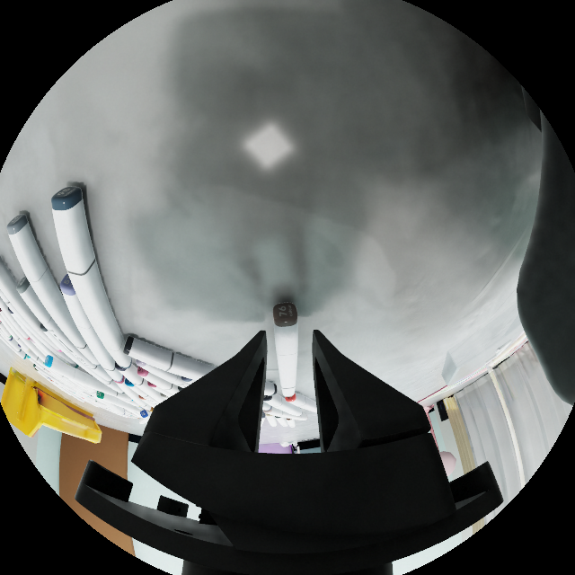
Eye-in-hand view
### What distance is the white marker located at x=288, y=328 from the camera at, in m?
The white marker located at x=288, y=328 sits about 0.111m away.

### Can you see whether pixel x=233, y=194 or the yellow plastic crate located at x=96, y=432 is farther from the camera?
The yellow plastic crate located at x=96, y=432, by depth.

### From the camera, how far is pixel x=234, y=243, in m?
Its depth is about 0.086m.

